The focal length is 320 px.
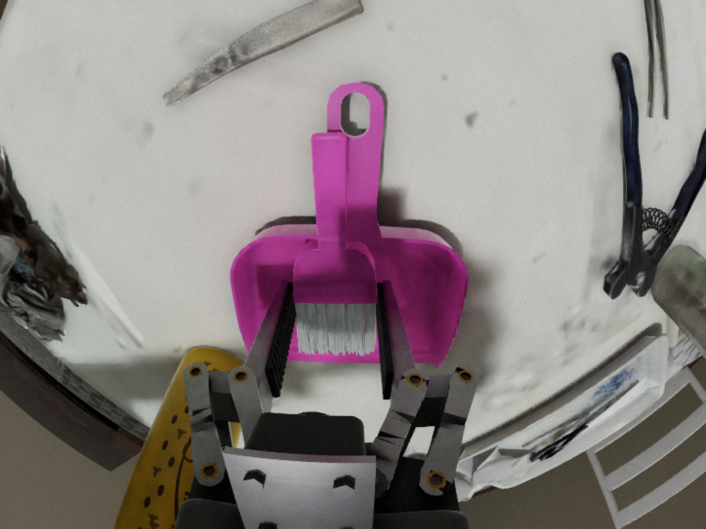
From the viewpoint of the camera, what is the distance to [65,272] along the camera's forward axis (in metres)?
0.175

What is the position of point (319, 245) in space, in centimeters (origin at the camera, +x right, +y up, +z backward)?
(-1.6, 0.9, -15.0)

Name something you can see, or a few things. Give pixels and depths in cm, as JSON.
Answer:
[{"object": "long steel tweezers", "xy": [653, 57], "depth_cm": 10.2}, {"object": "blue handled tile nippers", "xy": [643, 264], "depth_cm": 16.7}, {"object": "small pink brush", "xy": [331, 273], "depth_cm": 16.1}, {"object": "white dining chair", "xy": [665, 444], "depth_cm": 40.9}]

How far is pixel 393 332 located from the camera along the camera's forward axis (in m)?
0.138

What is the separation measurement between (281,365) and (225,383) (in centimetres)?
3.1

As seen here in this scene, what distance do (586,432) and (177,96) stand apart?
0.543 meters

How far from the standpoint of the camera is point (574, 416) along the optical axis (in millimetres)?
284

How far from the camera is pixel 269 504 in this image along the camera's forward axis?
0.159 ft

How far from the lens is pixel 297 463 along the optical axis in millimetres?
47

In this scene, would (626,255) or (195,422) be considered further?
(626,255)

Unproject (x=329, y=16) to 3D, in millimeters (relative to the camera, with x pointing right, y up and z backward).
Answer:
(-10, 108, -111)

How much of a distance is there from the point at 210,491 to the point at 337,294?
4.51 inches

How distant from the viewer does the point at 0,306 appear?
0.149 m

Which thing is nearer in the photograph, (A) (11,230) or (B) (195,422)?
(B) (195,422)

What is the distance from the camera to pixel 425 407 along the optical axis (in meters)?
0.111

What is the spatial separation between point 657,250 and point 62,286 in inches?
17.46

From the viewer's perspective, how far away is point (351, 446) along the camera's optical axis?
0.175ft

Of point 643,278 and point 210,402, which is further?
point 643,278
